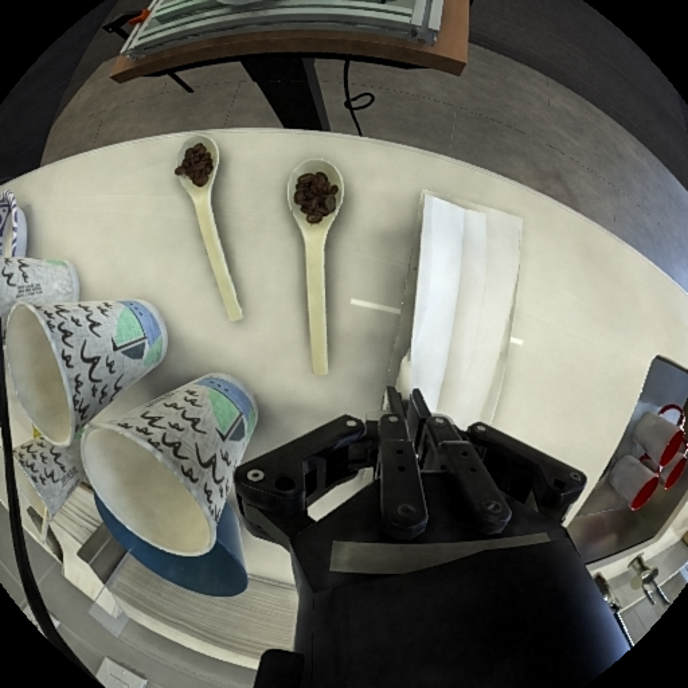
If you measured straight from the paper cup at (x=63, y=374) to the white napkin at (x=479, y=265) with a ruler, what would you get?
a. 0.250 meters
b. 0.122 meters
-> a
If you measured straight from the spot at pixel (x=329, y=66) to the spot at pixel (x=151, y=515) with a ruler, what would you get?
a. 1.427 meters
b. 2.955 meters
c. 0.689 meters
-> a
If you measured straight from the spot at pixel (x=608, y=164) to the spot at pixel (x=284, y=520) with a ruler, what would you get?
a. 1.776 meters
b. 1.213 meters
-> a
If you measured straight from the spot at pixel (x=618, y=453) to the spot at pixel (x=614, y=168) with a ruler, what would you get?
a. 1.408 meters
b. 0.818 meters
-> a
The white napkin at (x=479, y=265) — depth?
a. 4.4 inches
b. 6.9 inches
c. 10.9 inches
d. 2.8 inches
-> b
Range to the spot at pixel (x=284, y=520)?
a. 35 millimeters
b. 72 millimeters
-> b
